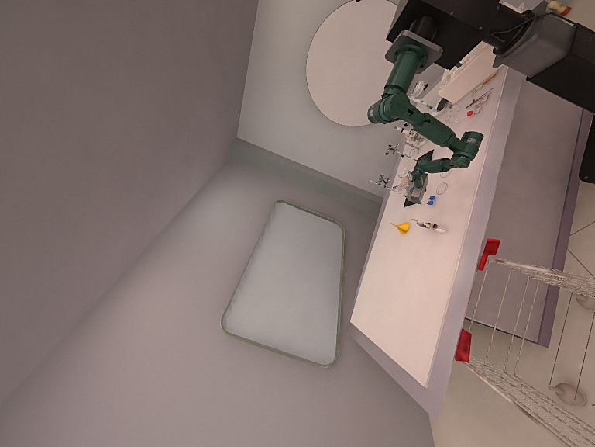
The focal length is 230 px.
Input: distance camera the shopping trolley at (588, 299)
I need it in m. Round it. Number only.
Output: 1.2
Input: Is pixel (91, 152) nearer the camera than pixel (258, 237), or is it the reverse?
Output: pixel (91, 152)
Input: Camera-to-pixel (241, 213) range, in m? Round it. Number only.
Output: 2.7
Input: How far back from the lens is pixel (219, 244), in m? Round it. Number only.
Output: 2.3
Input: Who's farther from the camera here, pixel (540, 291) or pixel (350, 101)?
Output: pixel (350, 101)
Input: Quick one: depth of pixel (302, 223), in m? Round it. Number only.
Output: 2.9
